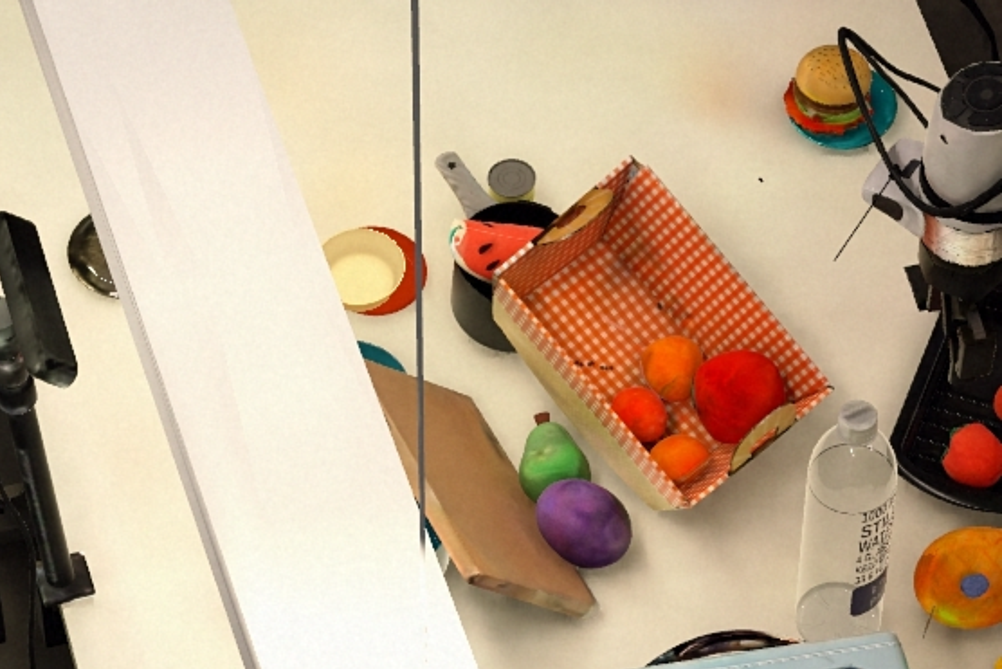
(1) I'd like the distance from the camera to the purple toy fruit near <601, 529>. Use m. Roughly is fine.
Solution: 4.5 meters
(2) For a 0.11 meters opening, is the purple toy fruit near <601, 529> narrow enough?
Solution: yes
